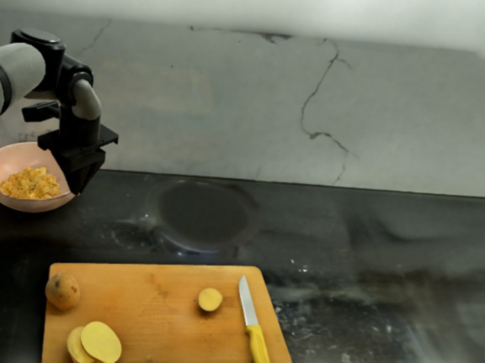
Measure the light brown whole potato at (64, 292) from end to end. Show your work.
True size ≈ 5.3 cm
Edge pixels: (50, 278), (76, 304)
Size in pixels = sqrt((76 - 50)^2 + (304 - 278)^2) = 37 px
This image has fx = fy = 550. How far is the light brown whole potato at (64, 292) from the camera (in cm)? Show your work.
Depth = focal length * true size / size in pixels = 550 * 5.3 / 37 = 78.8 cm
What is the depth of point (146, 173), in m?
1.083
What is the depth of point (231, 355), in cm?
74.2
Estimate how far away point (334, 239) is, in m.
1.005
